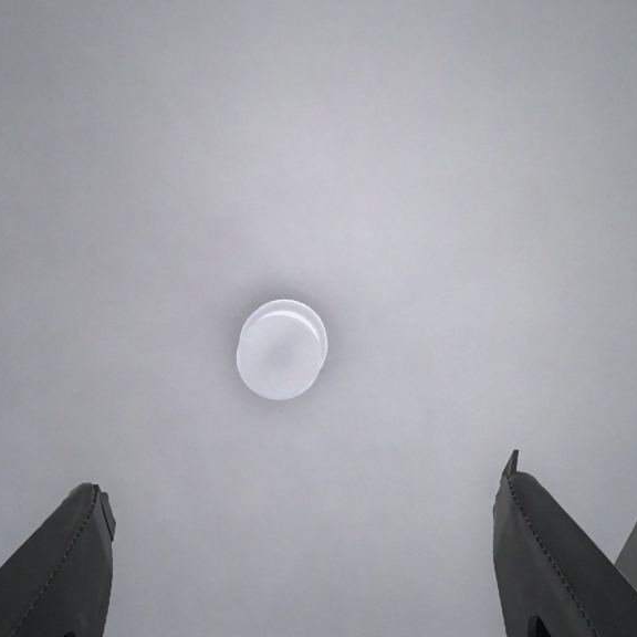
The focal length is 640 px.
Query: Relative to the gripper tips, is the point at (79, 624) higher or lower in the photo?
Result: lower
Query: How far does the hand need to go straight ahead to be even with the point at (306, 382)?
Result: 19 mm
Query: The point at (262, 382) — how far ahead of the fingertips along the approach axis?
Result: 20 mm
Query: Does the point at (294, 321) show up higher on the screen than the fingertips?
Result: yes
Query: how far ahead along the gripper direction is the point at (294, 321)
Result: 25 mm
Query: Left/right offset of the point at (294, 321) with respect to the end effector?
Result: left: 2 mm
